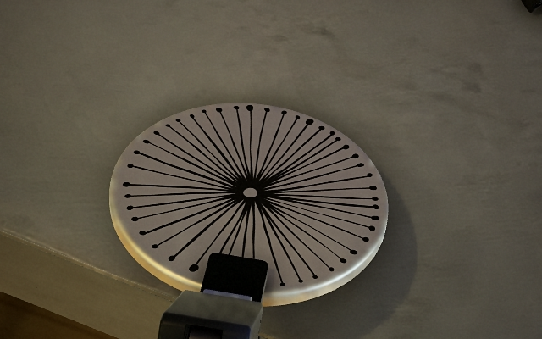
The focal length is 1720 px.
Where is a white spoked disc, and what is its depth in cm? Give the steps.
Pixel: (323, 216)
Edges: (111, 176), (386, 228)
Size in pixels = sqrt((386 - 111)**2 + (228 - 176)**2) = 280 px
True size ~ 10.4 cm
Distance from the camera = focal length * true size / size in pixels = 1720 * 10.4 / 280 = 63.9 cm
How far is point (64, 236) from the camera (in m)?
0.67
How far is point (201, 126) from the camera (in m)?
0.67
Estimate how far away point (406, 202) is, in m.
0.68
